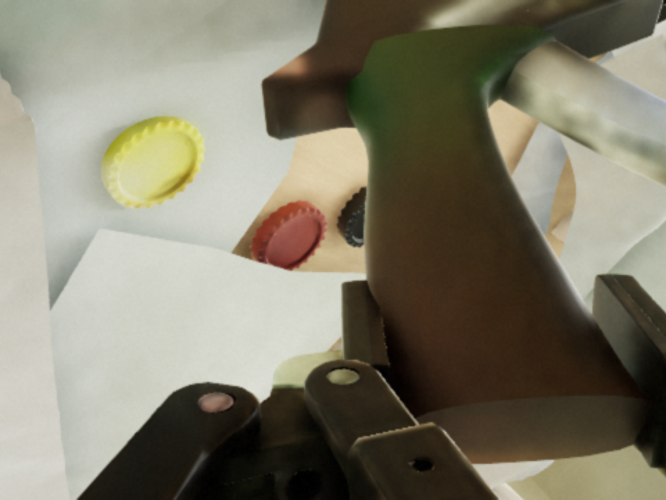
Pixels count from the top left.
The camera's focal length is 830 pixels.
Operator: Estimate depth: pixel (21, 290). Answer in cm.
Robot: 21.7
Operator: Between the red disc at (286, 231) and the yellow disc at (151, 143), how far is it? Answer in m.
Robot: 0.084
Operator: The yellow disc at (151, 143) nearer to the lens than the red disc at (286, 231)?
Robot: yes
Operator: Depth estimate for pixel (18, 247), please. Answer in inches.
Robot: 8.2
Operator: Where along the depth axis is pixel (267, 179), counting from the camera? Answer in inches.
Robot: 11.1
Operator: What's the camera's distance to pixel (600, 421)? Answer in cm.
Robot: 14.0
